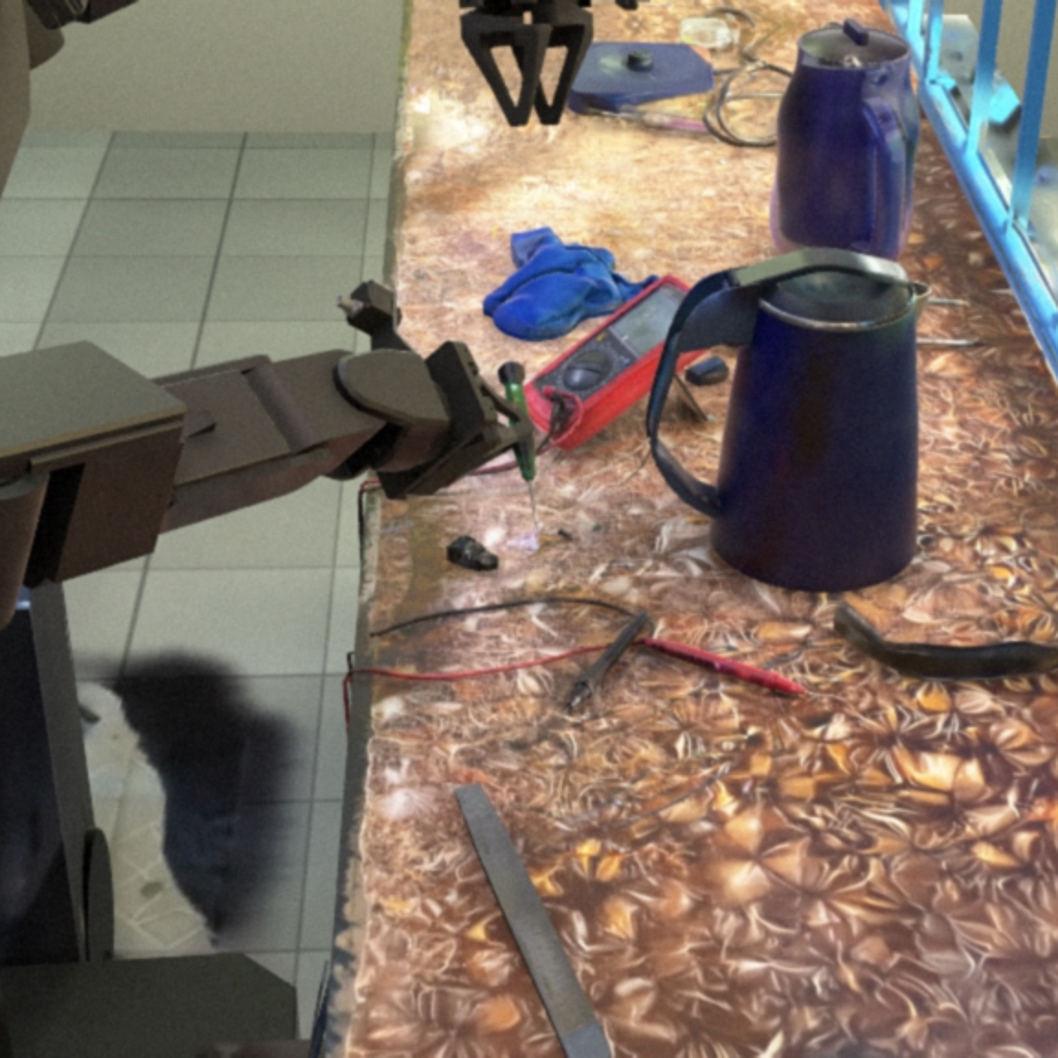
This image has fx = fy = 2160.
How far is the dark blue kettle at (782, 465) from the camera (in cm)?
164.1
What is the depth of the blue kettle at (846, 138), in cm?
206.9
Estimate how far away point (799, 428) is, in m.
1.577
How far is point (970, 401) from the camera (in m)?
1.913
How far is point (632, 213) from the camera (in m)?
2.230
